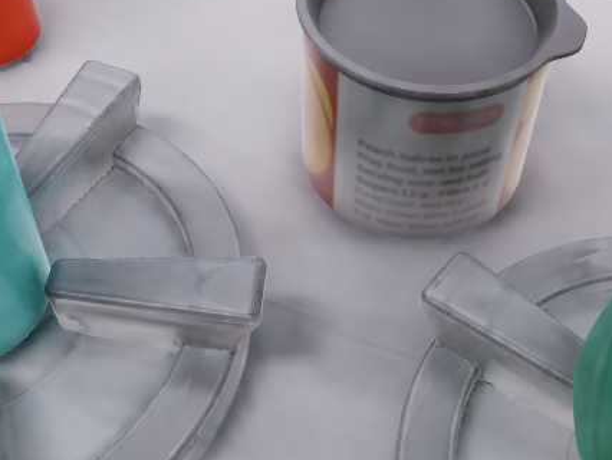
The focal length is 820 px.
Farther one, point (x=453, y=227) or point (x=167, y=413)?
point (x=453, y=227)
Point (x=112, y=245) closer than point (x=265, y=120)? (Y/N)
Y
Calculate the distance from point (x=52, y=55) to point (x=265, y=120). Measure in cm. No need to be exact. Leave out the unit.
7
